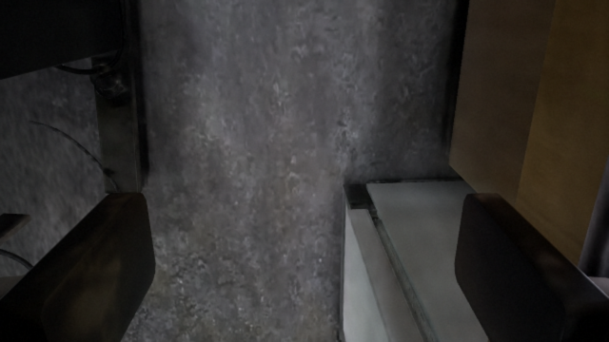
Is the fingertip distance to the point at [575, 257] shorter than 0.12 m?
yes
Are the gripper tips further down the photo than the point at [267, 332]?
no
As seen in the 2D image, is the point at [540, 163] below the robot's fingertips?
no
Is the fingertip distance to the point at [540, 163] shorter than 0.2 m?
yes
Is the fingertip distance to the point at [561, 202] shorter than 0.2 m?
yes
